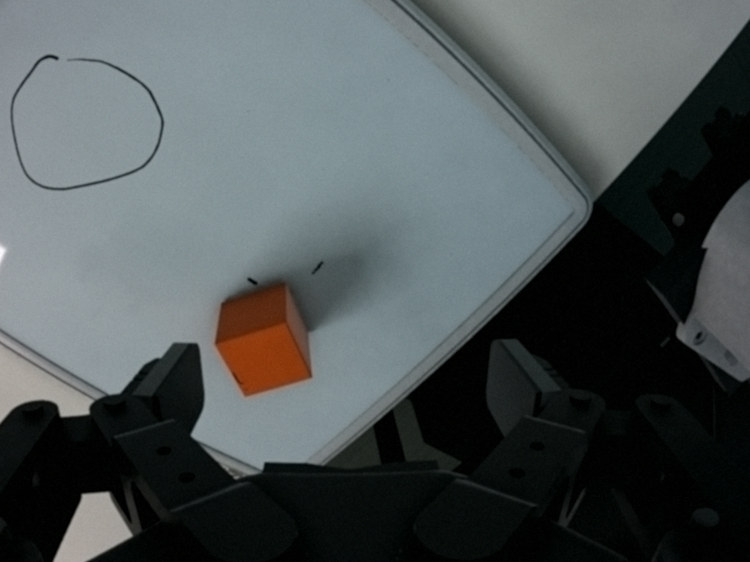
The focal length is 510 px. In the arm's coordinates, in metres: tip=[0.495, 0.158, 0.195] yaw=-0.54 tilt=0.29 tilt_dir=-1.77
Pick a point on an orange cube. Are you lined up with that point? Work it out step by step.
Orange cube: at (253, 357)
Going straight down, the gripper lands at: (310, 167)
Error right in the picture ≈ -0.042 m
Error up in the picture ≈ -0.108 m
Picture right, in the arm's axes = (cos(yaw), sin(yaw)) = (cos(-0.54), sin(-0.54)) = (0.858, -0.514)
Picture up, in the arm's axes = (-sin(yaw), cos(yaw)) = (0.514, 0.858)
Move = error right · picture right + error up · picture up = -0.042 · (0.858, -0.514) + (-0.108) · (0.514, 0.858) = (-0.092, -0.071) m
Target = tip + move = (0.495, 0.158) + (-0.092, -0.071) = (0.403, 0.087) m
Distance to move = √((-0.092)² + (-0.071)²) = 0.116 m
Lined up (within 0.02 m)? 0.116 ≥ 0.02, so no
